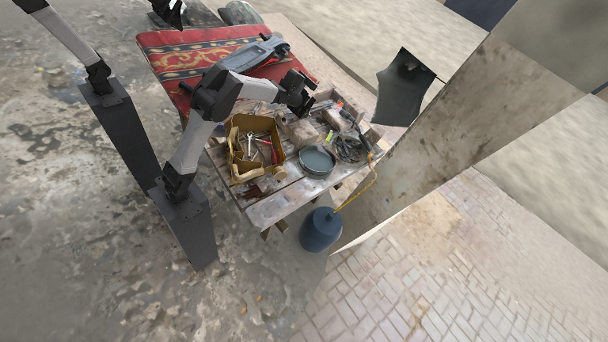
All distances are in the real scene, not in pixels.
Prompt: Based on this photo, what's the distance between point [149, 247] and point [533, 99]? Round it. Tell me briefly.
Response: Point [149, 247] and point [533, 99] sit about 1.8 m from each other.

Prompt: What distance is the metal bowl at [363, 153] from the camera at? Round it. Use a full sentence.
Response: Along the camera's viewing axis, the metal bowl at [363, 153] is 1.1 m out.

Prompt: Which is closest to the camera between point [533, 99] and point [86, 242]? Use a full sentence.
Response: Looking at point [533, 99] and point [86, 242], the camera sits closer to point [533, 99].

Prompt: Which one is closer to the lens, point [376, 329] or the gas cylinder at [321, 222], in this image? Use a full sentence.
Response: Of point [376, 329] and the gas cylinder at [321, 222], the lower depth value goes to the gas cylinder at [321, 222].

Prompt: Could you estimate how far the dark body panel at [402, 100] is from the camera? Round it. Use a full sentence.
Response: The dark body panel at [402, 100] lies at roughly 1.2 m from the camera.

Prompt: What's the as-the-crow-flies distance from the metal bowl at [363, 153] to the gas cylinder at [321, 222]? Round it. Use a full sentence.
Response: As the crow flies, the metal bowl at [363, 153] to the gas cylinder at [321, 222] is 0.5 m.

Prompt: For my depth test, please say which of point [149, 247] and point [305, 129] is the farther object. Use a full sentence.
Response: Of point [149, 247] and point [305, 129], the more remote from the camera is point [149, 247].

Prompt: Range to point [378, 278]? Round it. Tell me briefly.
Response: Measured from the camera, point [378, 278] is 2.1 m away.

